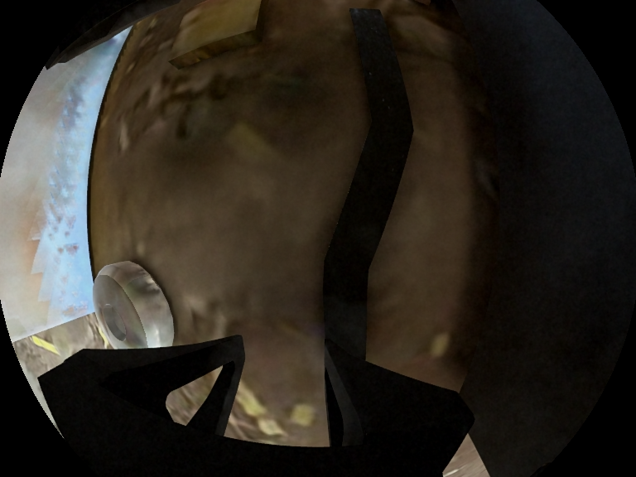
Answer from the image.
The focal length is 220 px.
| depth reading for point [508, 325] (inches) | 2.4 |
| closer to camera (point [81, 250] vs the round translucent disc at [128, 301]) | round translucent disc at [128, 301] |
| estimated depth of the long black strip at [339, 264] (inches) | 4.0 |
